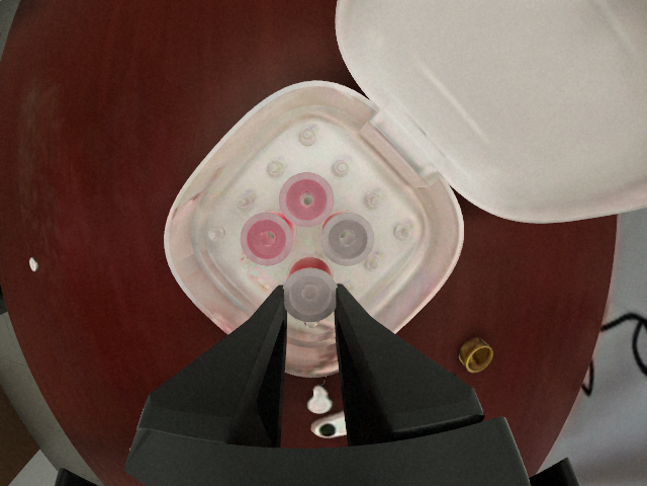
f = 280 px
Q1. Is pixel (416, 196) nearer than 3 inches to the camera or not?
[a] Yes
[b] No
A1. [b]

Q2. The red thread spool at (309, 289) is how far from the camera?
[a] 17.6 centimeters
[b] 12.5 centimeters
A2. [b]

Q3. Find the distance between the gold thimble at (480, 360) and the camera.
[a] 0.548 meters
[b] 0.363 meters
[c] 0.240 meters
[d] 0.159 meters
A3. [d]

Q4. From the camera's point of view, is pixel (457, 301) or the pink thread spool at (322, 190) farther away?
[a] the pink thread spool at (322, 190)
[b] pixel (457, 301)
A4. [b]

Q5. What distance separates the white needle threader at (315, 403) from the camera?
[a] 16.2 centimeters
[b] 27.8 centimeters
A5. [a]

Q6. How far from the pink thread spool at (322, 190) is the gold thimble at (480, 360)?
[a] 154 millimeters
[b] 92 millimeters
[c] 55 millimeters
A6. [a]

